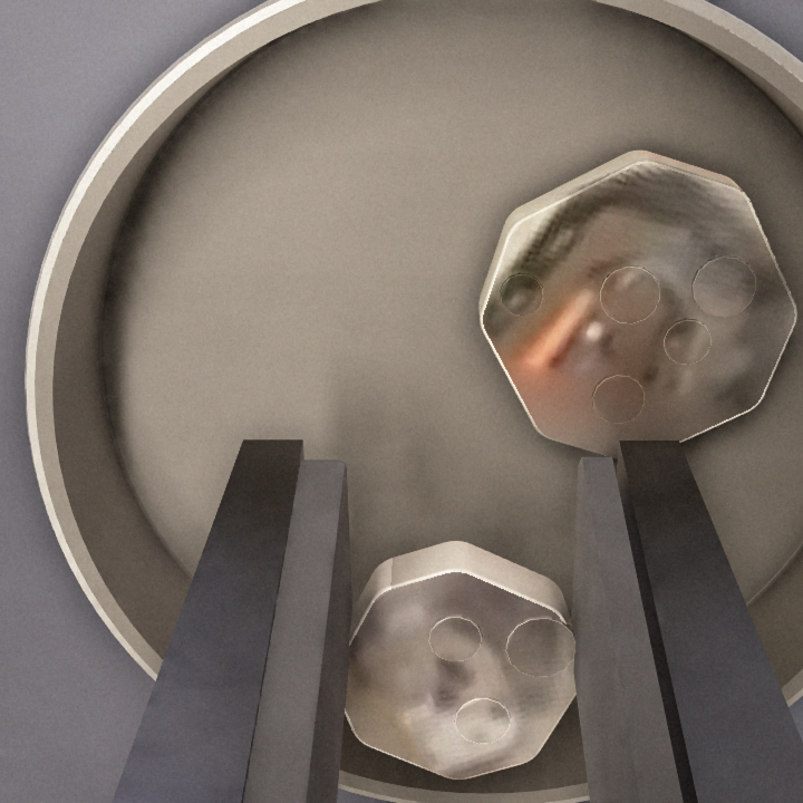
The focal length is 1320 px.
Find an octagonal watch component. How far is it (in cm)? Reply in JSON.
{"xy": [687, 272], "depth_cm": 10.0}
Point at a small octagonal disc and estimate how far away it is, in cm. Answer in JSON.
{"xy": [436, 619], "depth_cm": 9.1}
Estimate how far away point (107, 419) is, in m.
0.11
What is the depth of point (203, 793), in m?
0.06
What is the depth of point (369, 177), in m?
0.10
